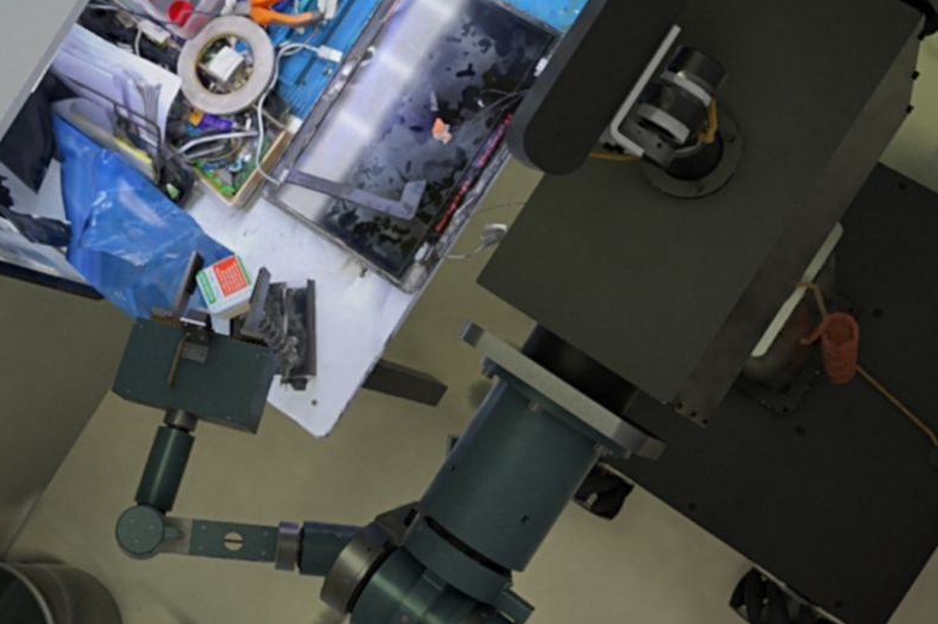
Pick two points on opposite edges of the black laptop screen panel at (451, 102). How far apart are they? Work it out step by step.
Actual size ≈ 34.6 cm
Edges: (352, 258), (514, 6)
Size in pixels = sqrt((514 - 352)^2 + (258 - 6)^2) = 300 px
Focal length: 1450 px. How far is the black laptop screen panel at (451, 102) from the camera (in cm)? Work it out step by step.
Distance from the camera = focal length * actual size / size in pixels = 1450 * 34.6 / 300 = 167.2 cm
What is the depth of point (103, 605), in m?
2.443
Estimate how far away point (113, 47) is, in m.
1.755
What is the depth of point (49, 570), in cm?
240.2
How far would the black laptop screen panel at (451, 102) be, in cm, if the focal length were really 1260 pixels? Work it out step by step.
Distance from the camera = focal length * actual size / size in pixels = 1260 * 34.6 / 300 = 145.3 cm
